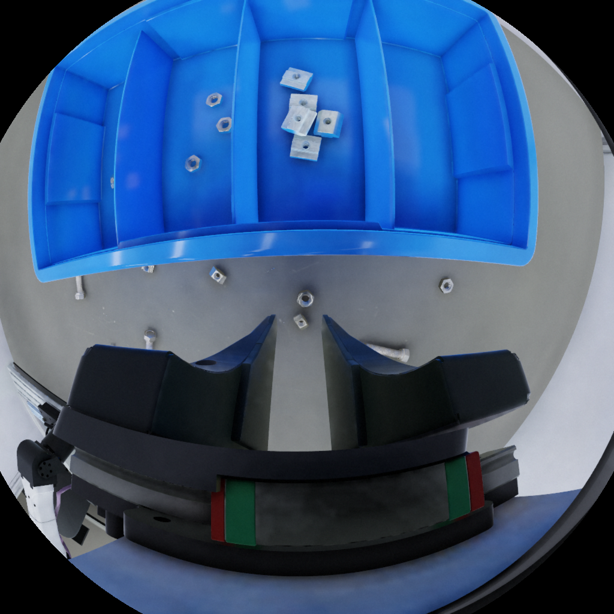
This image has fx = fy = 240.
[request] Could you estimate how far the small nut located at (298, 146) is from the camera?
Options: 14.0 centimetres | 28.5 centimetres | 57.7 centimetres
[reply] 14.0 centimetres
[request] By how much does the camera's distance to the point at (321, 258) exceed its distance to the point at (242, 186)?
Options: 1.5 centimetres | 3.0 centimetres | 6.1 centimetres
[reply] 6.1 centimetres
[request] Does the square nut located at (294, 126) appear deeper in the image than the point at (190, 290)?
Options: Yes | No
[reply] No
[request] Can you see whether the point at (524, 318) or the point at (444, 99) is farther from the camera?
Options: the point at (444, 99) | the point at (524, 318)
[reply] the point at (524, 318)
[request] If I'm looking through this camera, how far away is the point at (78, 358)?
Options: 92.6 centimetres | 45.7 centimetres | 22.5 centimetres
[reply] 22.5 centimetres
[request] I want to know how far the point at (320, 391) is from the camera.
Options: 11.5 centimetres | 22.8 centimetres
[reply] 22.8 centimetres
